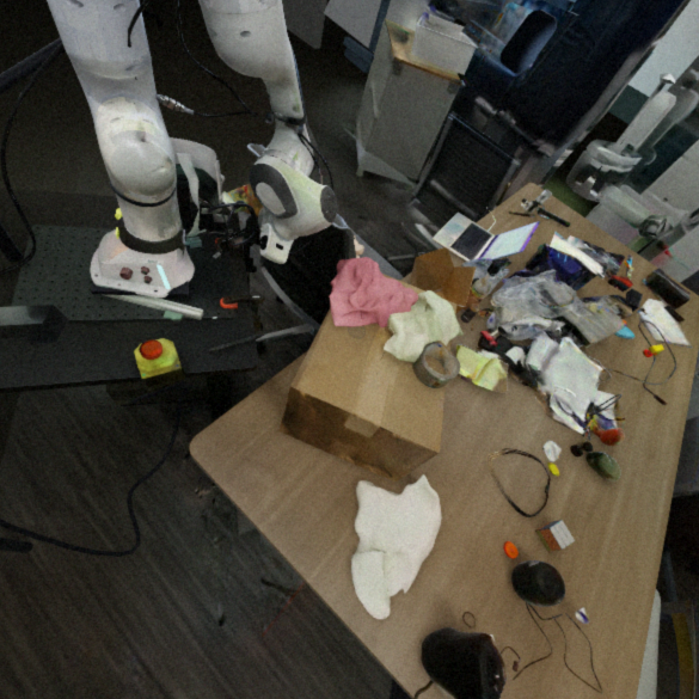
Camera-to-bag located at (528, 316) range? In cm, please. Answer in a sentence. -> The distance from the camera to the bag located at (528, 316) is 133.9 centimeters.
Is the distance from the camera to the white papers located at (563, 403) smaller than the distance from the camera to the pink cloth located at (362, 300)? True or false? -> False
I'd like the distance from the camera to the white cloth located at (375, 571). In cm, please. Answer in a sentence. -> Measured from the camera, the white cloth located at (375, 571) is 79.4 centimeters away.
